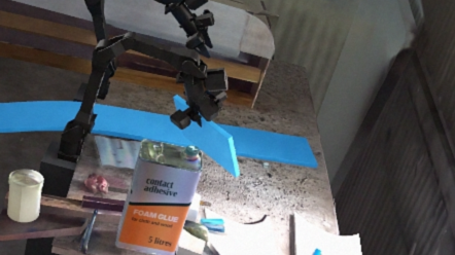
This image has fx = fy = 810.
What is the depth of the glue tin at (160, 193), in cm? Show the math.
True size ≈ 31.9 cm
Edges: (145, 252), (174, 145)
Apparent size = √((174 - 145)² + (252 - 145)²) = 111 px
Distance = focal length × true size / apparent size = 810 × 31.9 / 111 = 232.8 cm
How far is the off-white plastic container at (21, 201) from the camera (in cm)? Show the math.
True size ≈ 8.2 cm
Edges: (8, 201), (39, 203)
Apparent size = √((39 - 8)² + (203 - 201)²) = 31 px
Distance = focal length × true size / apparent size = 810 × 8.2 / 31 = 214.3 cm
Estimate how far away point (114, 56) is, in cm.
235.9
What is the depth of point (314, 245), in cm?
254.9
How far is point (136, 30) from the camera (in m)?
3.004
